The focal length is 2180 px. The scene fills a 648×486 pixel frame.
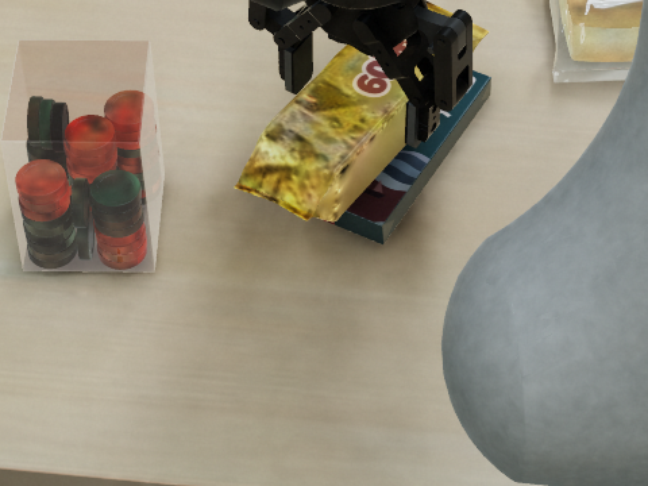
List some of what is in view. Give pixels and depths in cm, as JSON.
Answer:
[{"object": "clear box", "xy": [97, 147], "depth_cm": 123.3}]

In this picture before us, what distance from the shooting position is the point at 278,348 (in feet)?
4.186

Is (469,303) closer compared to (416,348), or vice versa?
(469,303)

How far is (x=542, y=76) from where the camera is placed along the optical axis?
142.1 cm

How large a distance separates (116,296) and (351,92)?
7.41 inches

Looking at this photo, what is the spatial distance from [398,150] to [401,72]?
9.0 cm

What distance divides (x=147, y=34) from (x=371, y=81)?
0.197 metres

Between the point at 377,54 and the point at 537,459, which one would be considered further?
the point at 377,54

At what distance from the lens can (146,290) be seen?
1.307 meters

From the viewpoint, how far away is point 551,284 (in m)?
0.778

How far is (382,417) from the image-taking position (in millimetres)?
1241

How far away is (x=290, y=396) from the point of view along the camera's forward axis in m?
1.253

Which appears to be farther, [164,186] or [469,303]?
[164,186]

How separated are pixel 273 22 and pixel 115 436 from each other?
0.271m

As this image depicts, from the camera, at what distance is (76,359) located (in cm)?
127.3

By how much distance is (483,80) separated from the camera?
139.4cm

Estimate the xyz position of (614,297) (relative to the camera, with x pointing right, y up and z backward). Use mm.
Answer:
(102, -19, -765)

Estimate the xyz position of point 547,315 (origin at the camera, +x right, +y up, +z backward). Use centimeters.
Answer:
(7.9, -2.6, -77.7)
